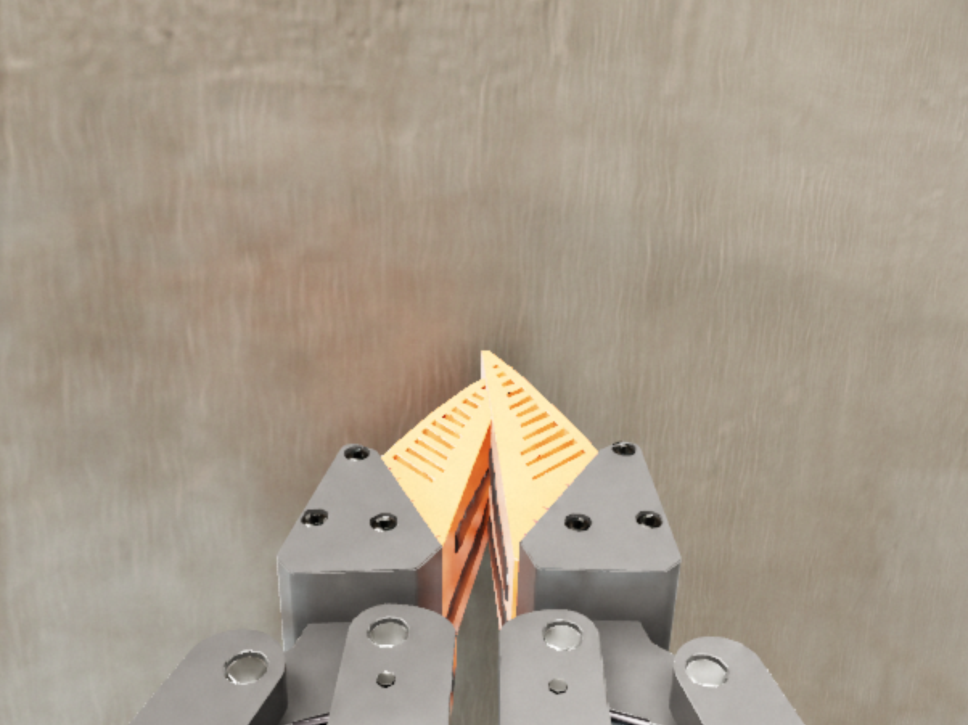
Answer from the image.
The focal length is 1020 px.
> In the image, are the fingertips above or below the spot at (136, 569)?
above
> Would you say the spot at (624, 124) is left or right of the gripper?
right
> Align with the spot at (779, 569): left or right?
right
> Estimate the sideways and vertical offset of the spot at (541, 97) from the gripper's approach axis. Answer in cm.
right by 1.1 cm, up by 5.9 cm
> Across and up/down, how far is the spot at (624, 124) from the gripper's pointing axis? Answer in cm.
right by 2.9 cm, up by 5.1 cm
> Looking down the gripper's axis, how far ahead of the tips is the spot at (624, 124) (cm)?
3.2 cm
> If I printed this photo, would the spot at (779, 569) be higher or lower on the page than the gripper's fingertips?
lower
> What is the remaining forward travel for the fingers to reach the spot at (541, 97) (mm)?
22 mm
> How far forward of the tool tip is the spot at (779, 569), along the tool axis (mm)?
48 mm
